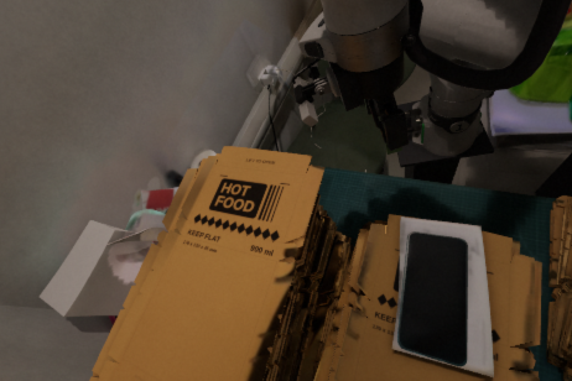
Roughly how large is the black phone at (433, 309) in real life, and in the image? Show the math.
Real size ≈ 16.4 cm
Opposite edges: (431, 358), (438, 235)
Size in pixels = √((438 - 431)² + (358 - 235)²) = 123 px
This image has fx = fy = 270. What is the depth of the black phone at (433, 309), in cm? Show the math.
Distance = focal length · real size / size in pixels = 270 · 16.4 / 123 = 36.0 cm
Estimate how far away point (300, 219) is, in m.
0.366
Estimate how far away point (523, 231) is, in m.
0.618
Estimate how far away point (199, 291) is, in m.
0.361
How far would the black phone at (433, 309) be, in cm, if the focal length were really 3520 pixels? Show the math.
Distance = focal length · real size / size in pixels = 3520 · 16.4 / 123 = 469.3 cm
